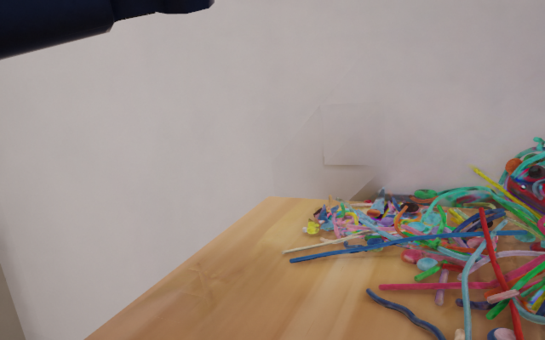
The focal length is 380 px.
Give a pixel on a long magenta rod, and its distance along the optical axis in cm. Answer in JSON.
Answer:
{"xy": [409, 286], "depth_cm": 43.3}

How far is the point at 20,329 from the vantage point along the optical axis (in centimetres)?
150.2

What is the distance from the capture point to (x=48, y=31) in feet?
1.029

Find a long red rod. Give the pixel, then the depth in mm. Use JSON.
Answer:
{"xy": [488, 245], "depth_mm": 455}

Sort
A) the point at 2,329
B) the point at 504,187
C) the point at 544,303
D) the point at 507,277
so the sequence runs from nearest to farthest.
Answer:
the point at 544,303
the point at 507,277
the point at 504,187
the point at 2,329

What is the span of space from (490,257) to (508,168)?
7.03 inches

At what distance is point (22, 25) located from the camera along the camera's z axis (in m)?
0.300

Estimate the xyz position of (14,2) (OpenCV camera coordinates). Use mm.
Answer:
(-198, -129, 293)

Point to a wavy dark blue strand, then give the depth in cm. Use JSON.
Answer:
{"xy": [404, 308], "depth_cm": 39.8}

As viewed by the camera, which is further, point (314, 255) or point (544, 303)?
point (314, 255)

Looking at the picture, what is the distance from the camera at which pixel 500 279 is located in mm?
402

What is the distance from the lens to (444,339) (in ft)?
1.148

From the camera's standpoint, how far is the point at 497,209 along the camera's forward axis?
0.529 meters

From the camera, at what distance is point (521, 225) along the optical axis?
50.9 cm

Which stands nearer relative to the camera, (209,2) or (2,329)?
(209,2)

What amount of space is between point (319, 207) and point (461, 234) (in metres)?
0.240

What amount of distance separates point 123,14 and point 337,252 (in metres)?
0.380

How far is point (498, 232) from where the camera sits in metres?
0.488

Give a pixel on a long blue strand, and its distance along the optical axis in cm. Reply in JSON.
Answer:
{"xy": [455, 234], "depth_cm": 49.4}

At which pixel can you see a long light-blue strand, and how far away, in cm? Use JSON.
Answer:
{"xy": [465, 291], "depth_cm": 38.6}

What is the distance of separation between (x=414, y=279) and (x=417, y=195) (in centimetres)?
20.9

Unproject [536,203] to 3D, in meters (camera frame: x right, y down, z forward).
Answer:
(0.356, 0.045, 0.516)
